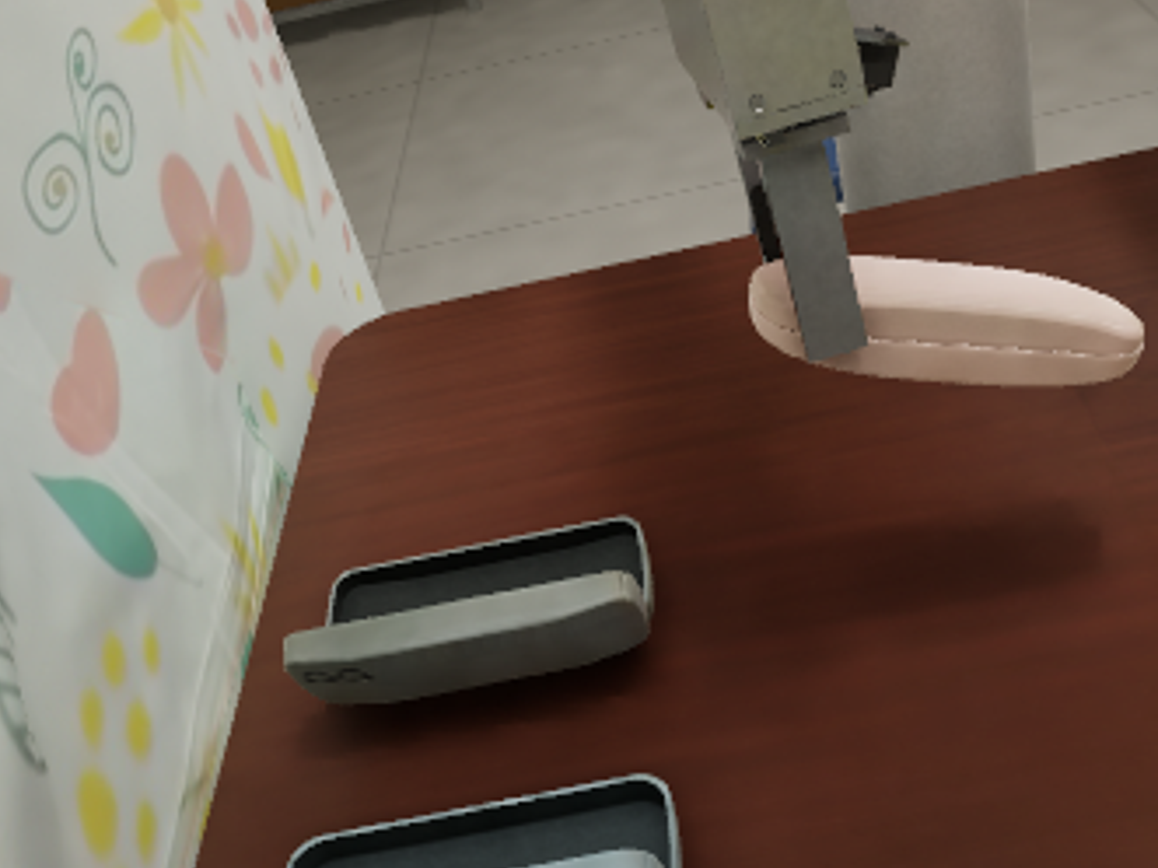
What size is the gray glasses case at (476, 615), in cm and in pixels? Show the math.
Real span ≈ 17.7 cm
Opposite edges: (283, 654), (650, 581)
Span in the image = sqrt((650 - 283)^2 + (654 - 581)^2) = 374 px
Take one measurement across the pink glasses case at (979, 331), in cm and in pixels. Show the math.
Real span ≈ 4.9 cm
Opposite edges: (975, 384), (985, 266)
Span in the image = sqrt((985 - 975)^2 + (384 - 266)^2) = 118 px
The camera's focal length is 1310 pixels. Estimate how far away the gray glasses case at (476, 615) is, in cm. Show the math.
Distance from the camera = focal length * real span / span in the image = 1310 * 17.7 / 374 = 62.0 cm
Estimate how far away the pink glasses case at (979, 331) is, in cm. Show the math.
Distance from the camera = focal length * real span / span in the image = 1310 * 4.9 / 118 = 54.4 cm
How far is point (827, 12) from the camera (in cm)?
40.6
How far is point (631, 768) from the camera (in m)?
0.569
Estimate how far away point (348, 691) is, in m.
0.596
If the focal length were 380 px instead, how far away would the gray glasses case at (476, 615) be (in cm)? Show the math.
Distance from the camera = focal length * real span / span in the image = 380 * 17.7 / 374 = 18.0 cm
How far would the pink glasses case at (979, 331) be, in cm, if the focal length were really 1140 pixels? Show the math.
Distance from the camera = focal length * real span / span in the image = 1140 * 4.9 / 118 = 47.3 cm
